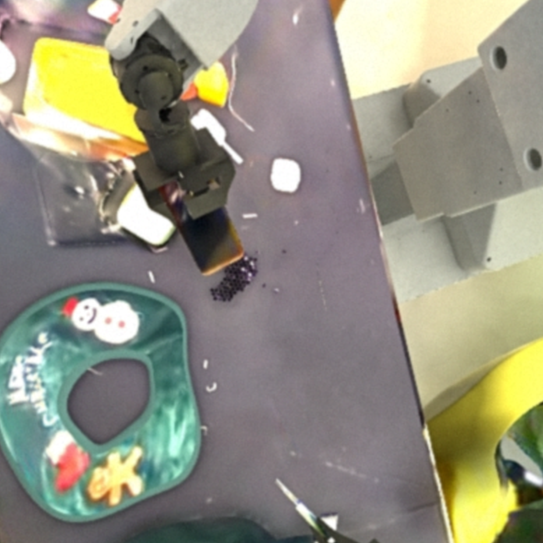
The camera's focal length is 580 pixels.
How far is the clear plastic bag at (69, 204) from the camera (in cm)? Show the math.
Physical size ≈ 15.6 cm
Edges: (69, 134), (69, 245)
Size in pixels = 245 - 134 = 111 px
Distance = focal length * physical size / size in pixels = 580 * 15.6 / 111 = 81.5 cm
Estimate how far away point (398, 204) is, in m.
1.253
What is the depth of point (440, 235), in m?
1.414
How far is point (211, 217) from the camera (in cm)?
78.6
